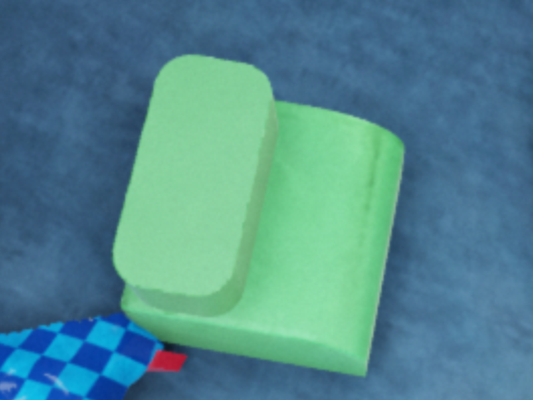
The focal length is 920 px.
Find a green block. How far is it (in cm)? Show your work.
Location: (229, 174)
Edges: (127, 188), (391, 236)
Apparent size = sqrt((391 - 127)^2 + (236 - 188)^2) = 268 px
Real size ≈ 6.9 cm
Depth = focal length * real size / apparent size = 920 * 6.9 / 268 = 23.7 cm
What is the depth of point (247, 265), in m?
0.23
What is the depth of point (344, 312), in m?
0.23
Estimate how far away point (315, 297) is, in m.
0.23
